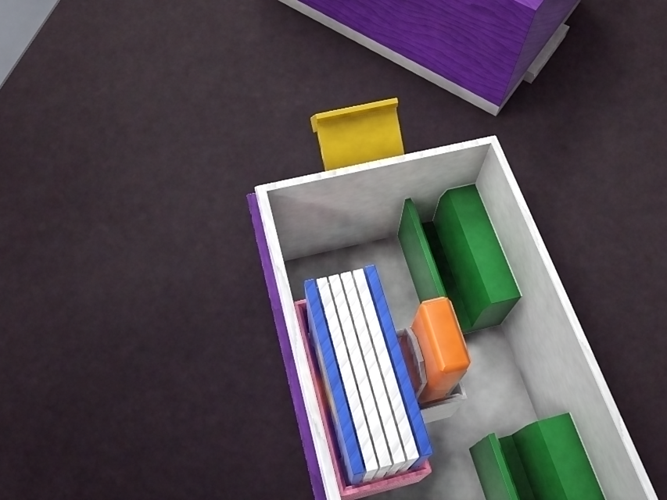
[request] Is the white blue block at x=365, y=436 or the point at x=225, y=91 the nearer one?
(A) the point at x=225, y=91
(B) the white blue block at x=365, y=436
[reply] (B)
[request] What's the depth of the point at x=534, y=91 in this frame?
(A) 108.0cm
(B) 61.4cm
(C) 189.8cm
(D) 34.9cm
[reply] (D)
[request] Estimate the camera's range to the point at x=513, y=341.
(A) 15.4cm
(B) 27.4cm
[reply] (B)
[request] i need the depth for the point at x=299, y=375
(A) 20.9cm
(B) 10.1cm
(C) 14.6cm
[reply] (A)
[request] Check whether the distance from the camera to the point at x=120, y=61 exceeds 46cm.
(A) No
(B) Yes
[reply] (A)
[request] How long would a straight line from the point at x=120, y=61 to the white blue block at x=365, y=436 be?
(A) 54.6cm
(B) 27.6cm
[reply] (B)
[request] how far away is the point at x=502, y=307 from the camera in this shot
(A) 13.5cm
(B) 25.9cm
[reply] (B)
